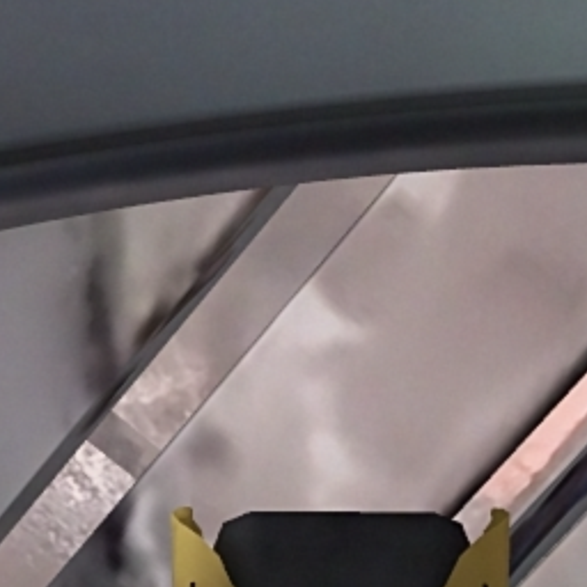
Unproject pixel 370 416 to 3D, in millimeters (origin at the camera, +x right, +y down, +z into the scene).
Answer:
(15, 25, 153)

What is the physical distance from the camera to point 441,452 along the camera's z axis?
0.498 feet

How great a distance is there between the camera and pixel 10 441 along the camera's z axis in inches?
6.34

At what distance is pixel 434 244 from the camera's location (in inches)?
5.92

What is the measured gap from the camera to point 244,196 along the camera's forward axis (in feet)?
0.50

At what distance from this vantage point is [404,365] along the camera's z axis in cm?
15.2

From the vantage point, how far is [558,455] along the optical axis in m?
0.55

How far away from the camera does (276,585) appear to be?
0.468 ft

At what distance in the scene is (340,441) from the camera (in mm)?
154

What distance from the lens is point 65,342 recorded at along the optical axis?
0.521 ft
